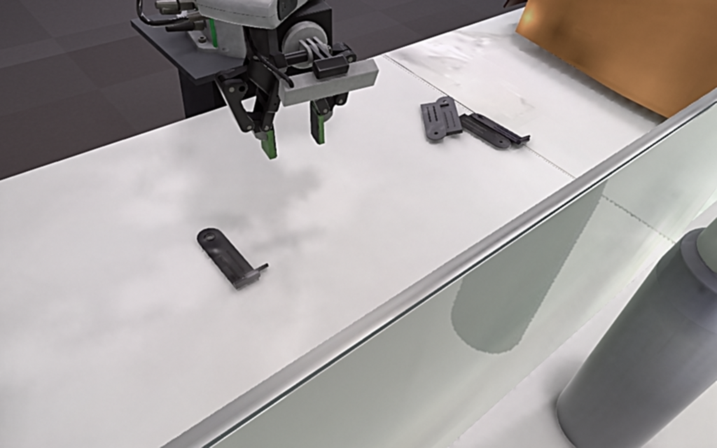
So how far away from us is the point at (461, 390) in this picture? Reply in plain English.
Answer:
Around 360 mm.
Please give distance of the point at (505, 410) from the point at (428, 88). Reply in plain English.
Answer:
Best guess: 578 mm.
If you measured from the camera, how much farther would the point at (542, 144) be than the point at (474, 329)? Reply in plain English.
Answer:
By about 550 mm.
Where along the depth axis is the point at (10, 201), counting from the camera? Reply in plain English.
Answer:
Its depth is about 646 mm.
